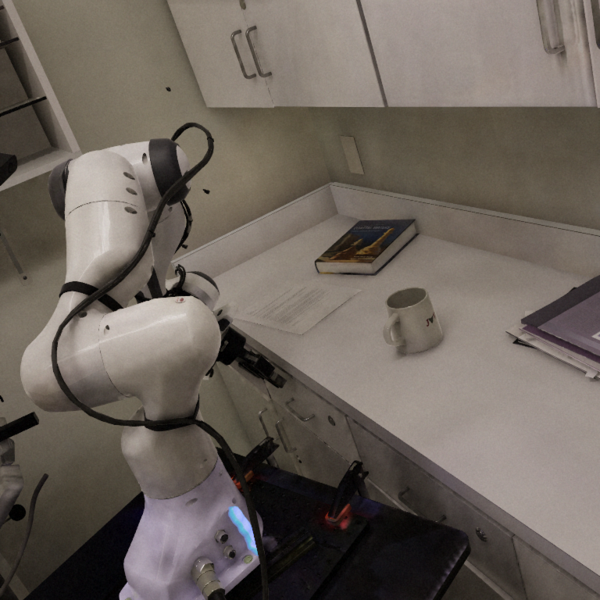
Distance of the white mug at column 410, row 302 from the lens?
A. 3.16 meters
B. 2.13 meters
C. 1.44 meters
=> C. 1.44 meters
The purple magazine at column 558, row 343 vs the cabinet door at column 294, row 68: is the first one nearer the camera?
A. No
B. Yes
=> B. Yes
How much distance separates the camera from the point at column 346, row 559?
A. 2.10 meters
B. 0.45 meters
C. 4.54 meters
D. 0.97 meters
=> D. 0.97 meters
